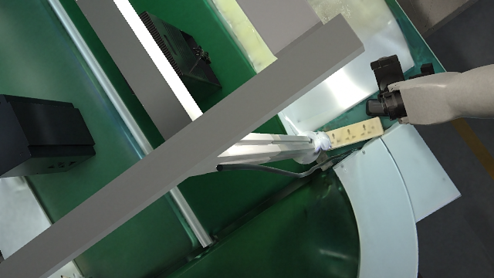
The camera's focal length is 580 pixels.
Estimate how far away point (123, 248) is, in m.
1.859
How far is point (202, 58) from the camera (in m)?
1.636
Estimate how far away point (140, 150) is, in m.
1.846
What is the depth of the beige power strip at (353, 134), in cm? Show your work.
Real size ≈ 5.4 cm
Opposite edges: (350, 124), (355, 142)
Size in the image = √((355 − 350)² + (142 − 124)²) = 19 px
Depth = focal length × real size ÷ size in the image = 580 × 5.4 ÷ 19 = 164.8 cm
